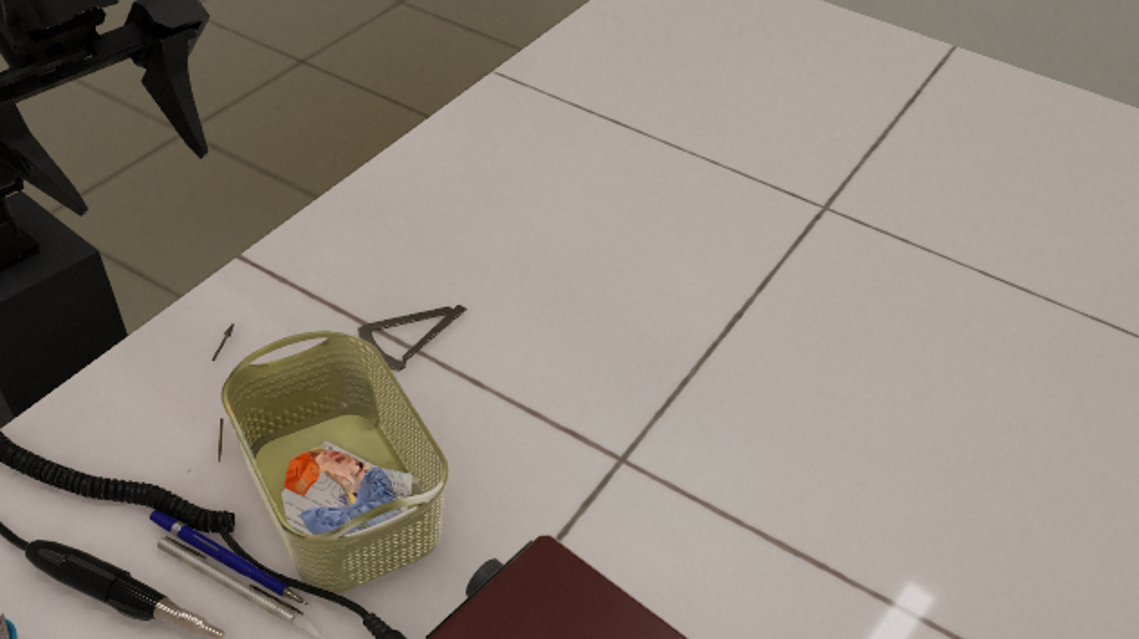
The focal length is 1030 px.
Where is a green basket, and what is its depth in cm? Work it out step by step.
Location: (262, 410)
Endpoints: (287, 336), (397, 570)
Span in the image = sqrt((397 - 287)^2 + (570 - 336)^2) = 259 px
Real span ≈ 20.8 cm
Depth = focal length * real span / span in the image = 1030 * 20.8 / 259 = 82.7 cm
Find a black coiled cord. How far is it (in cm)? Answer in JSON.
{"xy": [188, 515], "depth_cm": 80.5}
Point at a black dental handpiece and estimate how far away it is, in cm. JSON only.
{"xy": [56, 560], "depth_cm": 75.9}
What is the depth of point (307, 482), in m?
0.826
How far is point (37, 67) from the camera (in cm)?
62.8
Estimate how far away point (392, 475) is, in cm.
85.3
